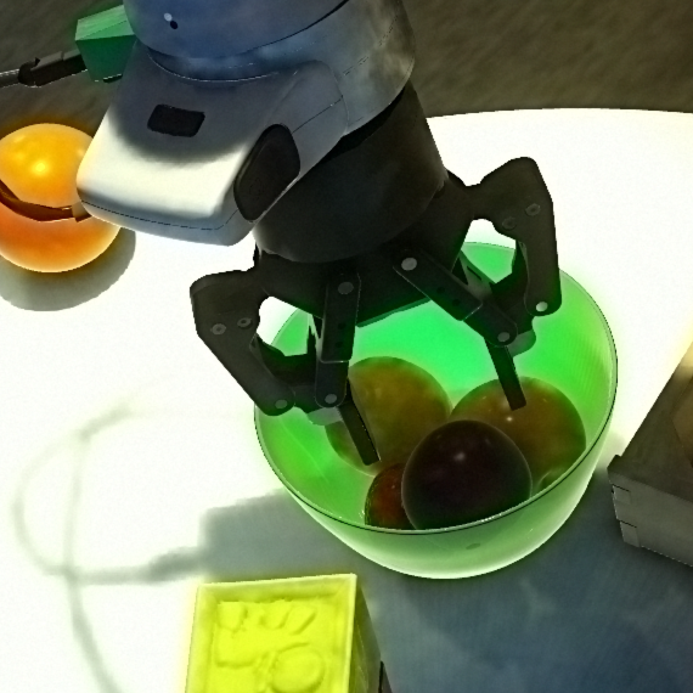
**Question:** Please report the distance between the lens and the yellow-green block seen at 266,651. Use a full sentence.
**Answer:** The photo places the yellow-green block seen at 266,651 at a depth of 80.5cm.

**Question:** what is distance of the surface at 68,603 to the camera
Use a full sentence.
**Answer:** The photo places the surface at 68,603 at a depth of 109.2cm.

**Question:** At what distance from the camera does the surface at 382,302 appear? Use a full sentence.
**Answer:** From the viewpoint of this photo, the surface at 382,302 is 92.6cm away.

**Question:** What distance is the surface at 479,223 from the camera at? Use a full sentence.
**Answer:** From the look of it, the surface at 479,223 is 118.1cm from the camera.

**Question:** Which of the two, the surface at 234,190 or the surface at 597,73, is further from the camera? Use a full sentence.
**Answer:** For the surface at 234,190 versus the surface at 597,73, the deeper object is the surface at 597,73.

**Question:** Measure the surface at 234,190 to the yellow-green block seen at 266,651, straight line. Use a full sentence.
**Answer:** The surface at 234,190 and the yellow-green block seen at 266,651 sit about 15.1cm from each other.

